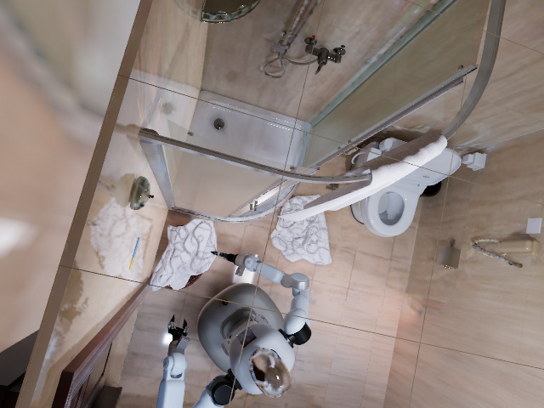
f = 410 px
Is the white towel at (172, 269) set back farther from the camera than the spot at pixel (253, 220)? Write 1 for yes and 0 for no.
0
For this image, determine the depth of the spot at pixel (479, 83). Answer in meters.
1.17 m
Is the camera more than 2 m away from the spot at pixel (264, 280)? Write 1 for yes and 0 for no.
1
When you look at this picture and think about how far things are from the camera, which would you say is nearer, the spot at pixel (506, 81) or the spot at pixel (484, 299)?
the spot at pixel (506, 81)
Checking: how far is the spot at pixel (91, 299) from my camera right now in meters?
0.90 m
